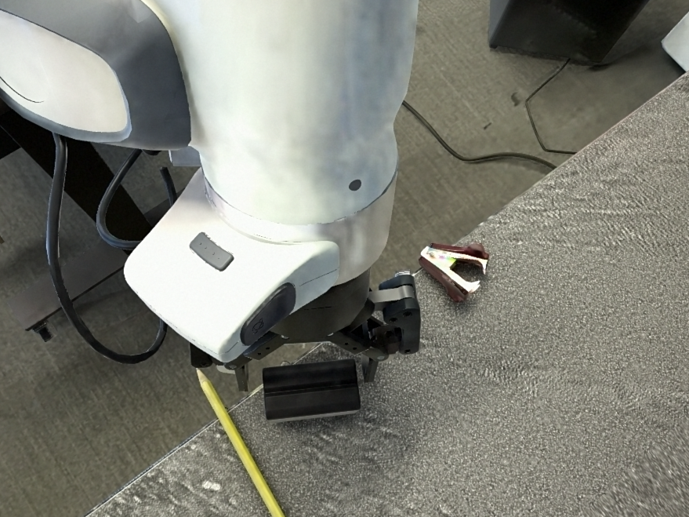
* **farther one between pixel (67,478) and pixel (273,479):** pixel (67,478)
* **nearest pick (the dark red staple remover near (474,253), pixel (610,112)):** the dark red staple remover near (474,253)
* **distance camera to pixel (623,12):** 144.9 cm
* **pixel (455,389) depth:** 49.5 cm
